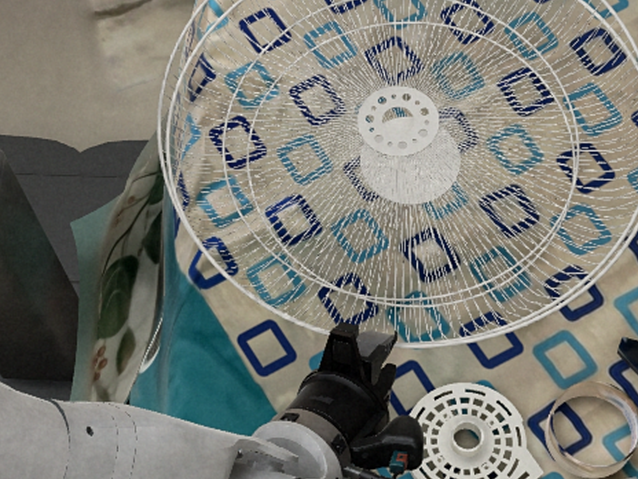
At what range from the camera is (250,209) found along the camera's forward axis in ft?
4.079

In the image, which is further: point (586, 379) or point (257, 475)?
point (586, 379)

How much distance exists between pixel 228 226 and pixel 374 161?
0.514 feet

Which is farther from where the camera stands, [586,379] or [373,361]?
[586,379]

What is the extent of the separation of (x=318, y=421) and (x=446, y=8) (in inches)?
22.45

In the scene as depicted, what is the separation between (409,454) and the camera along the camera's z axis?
3.129 ft

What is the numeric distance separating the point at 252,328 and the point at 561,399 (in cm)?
29.5

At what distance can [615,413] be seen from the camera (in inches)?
45.01

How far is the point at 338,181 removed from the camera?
1.255 metres

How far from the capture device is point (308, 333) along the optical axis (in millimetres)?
1184

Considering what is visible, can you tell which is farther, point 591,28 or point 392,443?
point 591,28

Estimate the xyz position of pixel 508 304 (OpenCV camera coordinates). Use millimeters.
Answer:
(180, 62, 1192)

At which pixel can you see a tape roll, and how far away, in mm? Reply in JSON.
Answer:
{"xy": [634, 424], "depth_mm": 1119}

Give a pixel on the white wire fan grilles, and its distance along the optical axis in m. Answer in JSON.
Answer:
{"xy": [431, 156], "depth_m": 1.223}

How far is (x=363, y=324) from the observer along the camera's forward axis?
1187 millimetres

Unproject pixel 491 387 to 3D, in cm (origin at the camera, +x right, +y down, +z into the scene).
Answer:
(16.0, 13.7, 115.7)

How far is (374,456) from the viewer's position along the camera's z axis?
0.953 meters

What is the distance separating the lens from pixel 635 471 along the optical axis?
1.119 m

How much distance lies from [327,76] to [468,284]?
255 mm
